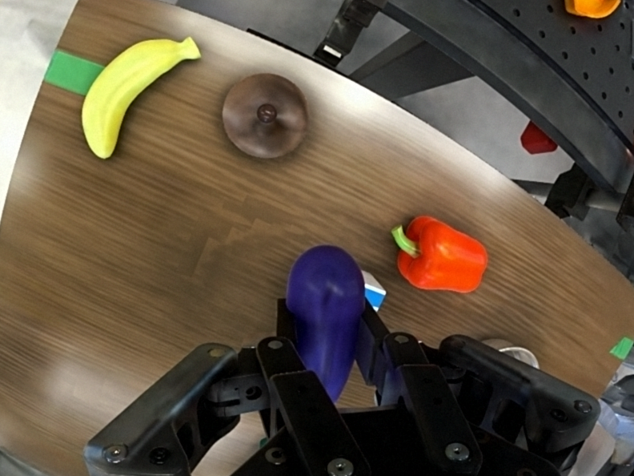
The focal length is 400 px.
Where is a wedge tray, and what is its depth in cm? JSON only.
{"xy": [589, 2], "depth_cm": 18.6}
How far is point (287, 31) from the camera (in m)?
0.835
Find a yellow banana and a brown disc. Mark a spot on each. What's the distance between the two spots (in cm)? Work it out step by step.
Yellow banana: pixel (159, 57), depth ~ 21.5 cm
Brown disc: pixel (278, 125), depth ~ 23.4 cm
Gap across the image ~ 8.3 cm
Depth gap = 23.4 - 21.5 = 1.9 cm
Total distance = sqrt(gap across the image**2 + depth gap**2) = sqrt(8.3**2 + 1.9**2) = 8.5 cm
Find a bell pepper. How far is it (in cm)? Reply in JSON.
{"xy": [446, 253], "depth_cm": 23.2}
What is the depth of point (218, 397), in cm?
11.8
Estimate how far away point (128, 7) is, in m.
0.225
